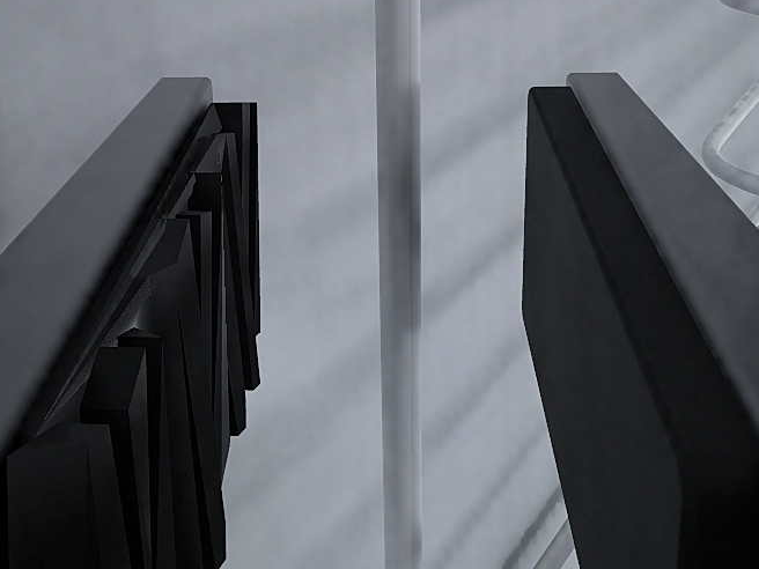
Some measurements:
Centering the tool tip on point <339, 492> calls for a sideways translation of 0.008 m to the left.
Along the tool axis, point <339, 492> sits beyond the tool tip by 0.073 m.
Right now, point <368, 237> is 0.091 m from the gripper tips.
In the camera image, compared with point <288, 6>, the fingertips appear lower.
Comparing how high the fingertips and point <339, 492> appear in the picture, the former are higher.
